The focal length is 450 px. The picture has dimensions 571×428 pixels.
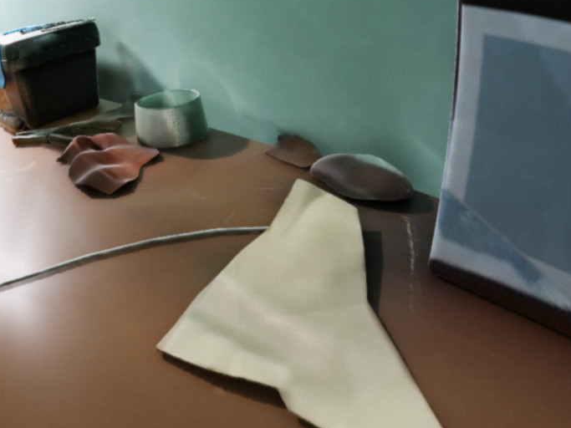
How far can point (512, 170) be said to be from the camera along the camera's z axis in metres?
0.15

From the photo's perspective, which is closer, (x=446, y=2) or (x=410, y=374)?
(x=410, y=374)

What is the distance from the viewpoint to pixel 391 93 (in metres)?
0.27

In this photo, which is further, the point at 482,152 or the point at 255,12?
the point at 255,12

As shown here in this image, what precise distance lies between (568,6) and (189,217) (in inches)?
8.33

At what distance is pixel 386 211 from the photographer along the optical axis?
9.81 inches

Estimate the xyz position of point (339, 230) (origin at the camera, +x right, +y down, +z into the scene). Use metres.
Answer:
(0.026, 0.008, 0.216)

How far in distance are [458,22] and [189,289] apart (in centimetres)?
15.7

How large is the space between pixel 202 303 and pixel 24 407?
8.6cm

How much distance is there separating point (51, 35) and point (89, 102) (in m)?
0.09

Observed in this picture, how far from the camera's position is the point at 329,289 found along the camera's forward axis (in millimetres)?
188

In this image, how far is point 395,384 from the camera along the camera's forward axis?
0.483 ft

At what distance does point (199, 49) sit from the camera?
0.36 m

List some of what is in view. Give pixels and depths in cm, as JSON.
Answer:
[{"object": "beige cloth", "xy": [282, 288], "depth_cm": 19.1}, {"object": "thin wire", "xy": [260, 229], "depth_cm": 23.4}, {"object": "small white cup", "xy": [164, 111], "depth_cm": 32.3}, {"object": "reddish-brown cloth", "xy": [112, 172], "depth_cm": 29.1}]

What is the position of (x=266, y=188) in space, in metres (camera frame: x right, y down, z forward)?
(-0.012, -0.016, 0.276)

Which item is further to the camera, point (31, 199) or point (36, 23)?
point (36, 23)

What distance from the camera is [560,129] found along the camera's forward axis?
133 mm

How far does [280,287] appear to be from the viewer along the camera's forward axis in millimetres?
192
